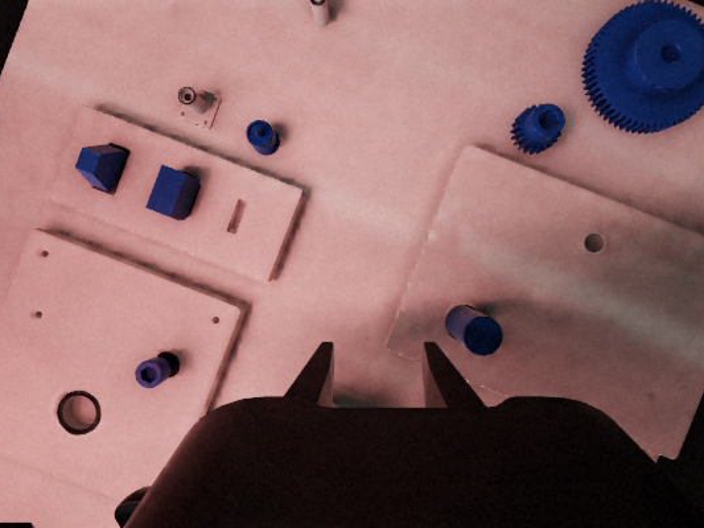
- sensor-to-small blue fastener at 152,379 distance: 20.0 centimeters
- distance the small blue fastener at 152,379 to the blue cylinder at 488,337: 15.1 centimeters
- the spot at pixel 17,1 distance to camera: 23.1 centimeters
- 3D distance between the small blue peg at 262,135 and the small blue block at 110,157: 7.1 centimeters
